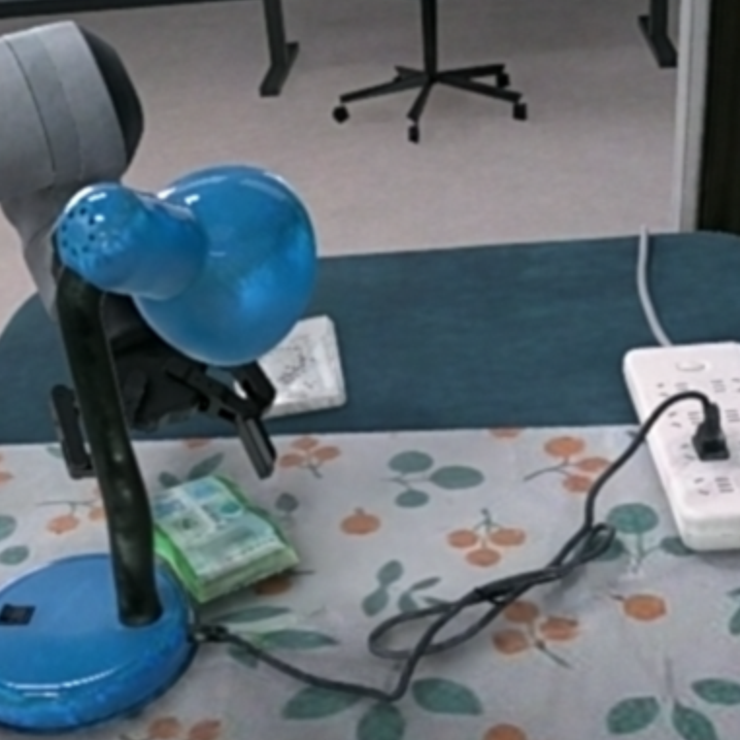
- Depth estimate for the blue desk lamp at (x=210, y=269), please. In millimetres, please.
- I'd estimate 676 mm.
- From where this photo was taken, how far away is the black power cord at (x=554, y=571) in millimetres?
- It's about 737 mm away.
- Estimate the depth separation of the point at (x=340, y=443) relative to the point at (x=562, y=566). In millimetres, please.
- 188 mm, approximately.
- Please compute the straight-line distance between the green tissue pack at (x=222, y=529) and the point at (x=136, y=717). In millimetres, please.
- Around 150 mm, point to point.
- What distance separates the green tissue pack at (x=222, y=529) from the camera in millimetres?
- That's 801 mm.
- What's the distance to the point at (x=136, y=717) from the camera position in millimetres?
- Somewhere near 689 mm.
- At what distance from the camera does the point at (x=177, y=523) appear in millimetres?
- About 811 mm.
